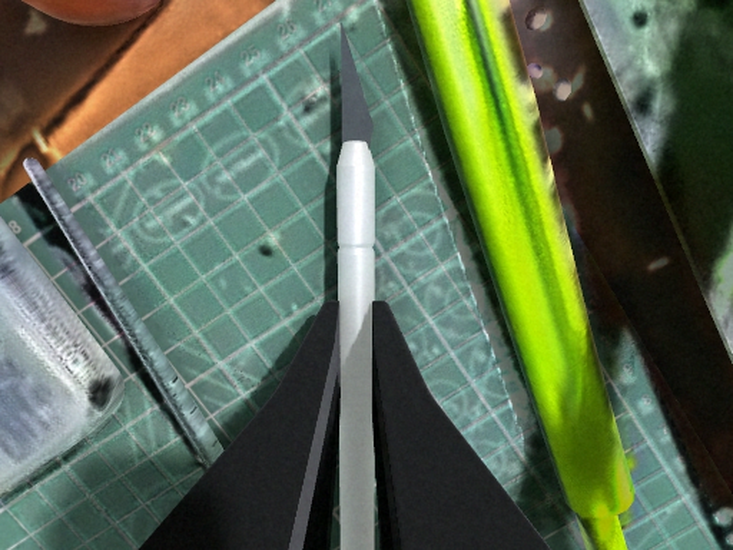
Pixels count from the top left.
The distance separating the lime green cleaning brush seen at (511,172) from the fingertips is 1.8 inches.
